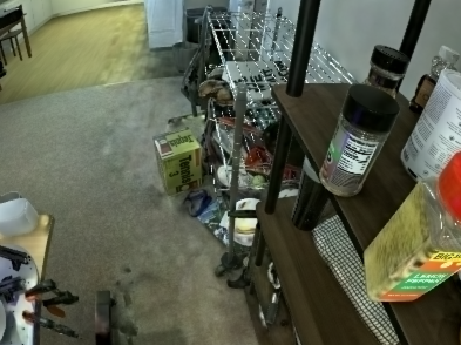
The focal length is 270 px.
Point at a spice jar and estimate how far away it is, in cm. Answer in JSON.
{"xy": [343, 154], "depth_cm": 26.6}
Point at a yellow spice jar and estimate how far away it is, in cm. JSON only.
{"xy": [443, 250], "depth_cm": 14.2}
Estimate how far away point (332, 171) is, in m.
0.289
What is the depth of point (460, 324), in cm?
19.8
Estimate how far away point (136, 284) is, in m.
1.133
